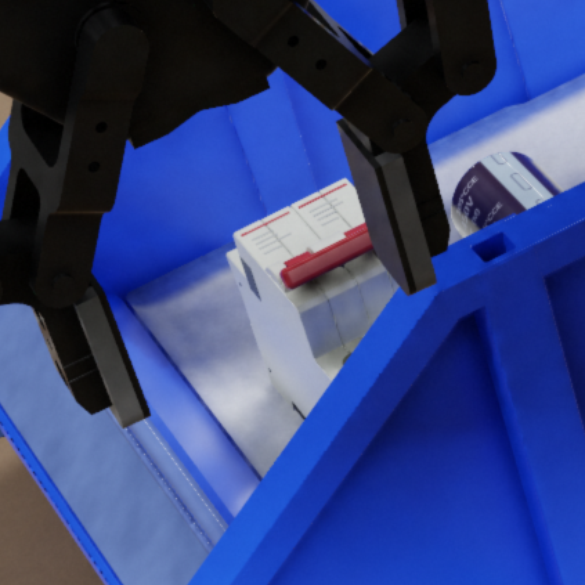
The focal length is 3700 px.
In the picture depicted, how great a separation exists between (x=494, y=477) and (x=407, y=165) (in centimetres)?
18.8

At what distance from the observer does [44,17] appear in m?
0.73

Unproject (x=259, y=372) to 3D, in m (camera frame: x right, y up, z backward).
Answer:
(-0.010, -0.023, -1.076)

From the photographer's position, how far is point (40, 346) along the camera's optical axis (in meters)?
1.05

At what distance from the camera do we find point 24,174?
0.77 metres

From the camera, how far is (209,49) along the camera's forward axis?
75.3 cm

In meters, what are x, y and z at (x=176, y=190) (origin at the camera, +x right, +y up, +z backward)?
(-0.035, 0.030, -1.103)

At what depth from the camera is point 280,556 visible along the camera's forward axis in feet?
3.05

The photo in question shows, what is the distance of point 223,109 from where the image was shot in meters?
1.09

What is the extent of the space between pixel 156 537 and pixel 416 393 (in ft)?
0.29

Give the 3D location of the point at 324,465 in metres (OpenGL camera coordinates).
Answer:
(0.008, -0.043, -0.921)

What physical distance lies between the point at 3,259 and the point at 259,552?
0.604ft

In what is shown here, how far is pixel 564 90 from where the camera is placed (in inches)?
44.85

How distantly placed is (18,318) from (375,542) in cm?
15.9

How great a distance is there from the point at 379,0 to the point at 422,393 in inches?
7.77

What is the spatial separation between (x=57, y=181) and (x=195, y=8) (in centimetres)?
4.5

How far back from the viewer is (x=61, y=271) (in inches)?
30.16

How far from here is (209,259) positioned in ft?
3.67
